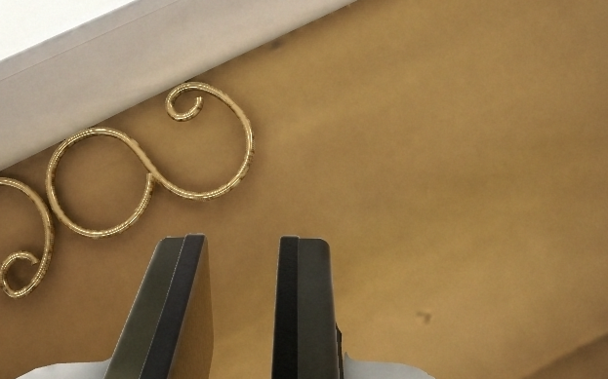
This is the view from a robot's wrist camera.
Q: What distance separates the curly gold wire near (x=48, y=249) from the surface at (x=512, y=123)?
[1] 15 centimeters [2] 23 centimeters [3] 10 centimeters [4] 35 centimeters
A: [1]
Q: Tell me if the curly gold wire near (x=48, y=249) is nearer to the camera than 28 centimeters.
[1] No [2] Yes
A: [2]
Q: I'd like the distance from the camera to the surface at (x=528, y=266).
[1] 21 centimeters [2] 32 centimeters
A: [1]
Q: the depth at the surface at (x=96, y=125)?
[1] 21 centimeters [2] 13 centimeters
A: [1]
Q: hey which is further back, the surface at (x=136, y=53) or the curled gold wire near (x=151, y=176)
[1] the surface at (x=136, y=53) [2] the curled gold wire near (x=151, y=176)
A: [2]
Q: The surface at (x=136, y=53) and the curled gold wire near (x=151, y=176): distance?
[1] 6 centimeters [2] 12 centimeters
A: [1]
